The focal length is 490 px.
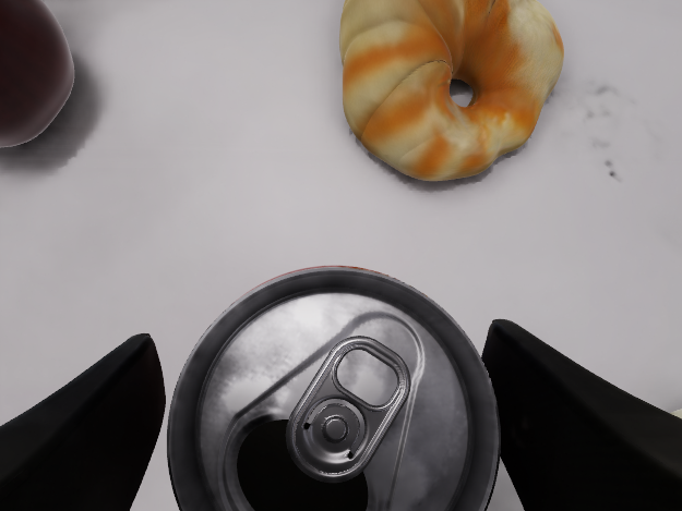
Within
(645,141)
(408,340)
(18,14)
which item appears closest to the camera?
(408,340)

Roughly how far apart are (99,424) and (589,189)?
235 mm

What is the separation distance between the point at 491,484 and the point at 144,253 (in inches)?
7.63

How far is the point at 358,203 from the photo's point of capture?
23.7 centimetres

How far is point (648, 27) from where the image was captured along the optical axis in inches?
10.15

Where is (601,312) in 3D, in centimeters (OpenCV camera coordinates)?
(12.3, 2.7, 23.3)

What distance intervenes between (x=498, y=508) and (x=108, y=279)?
0.203 metres

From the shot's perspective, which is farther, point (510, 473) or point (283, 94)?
point (283, 94)

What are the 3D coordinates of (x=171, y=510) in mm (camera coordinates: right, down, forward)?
(-73, 110, 212)

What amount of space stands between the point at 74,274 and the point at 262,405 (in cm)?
18.1

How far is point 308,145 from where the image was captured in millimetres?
241

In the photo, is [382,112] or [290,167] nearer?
[382,112]

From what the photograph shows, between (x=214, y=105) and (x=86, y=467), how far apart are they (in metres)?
0.194

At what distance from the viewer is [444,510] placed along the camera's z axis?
0.268 ft

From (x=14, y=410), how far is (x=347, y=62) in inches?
8.36

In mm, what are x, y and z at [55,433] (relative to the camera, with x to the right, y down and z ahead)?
(-44, 27, 76)

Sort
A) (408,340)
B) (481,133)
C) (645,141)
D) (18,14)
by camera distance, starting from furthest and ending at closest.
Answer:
(645,141), (481,133), (18,14), (408,340)

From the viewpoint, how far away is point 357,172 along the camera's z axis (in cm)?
23.9

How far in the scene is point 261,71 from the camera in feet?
0.806

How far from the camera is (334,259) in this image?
0.232 metres

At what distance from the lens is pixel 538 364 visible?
0.093m

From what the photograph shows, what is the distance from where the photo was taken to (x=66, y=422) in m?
0.079

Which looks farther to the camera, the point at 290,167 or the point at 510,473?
the point at 290,167
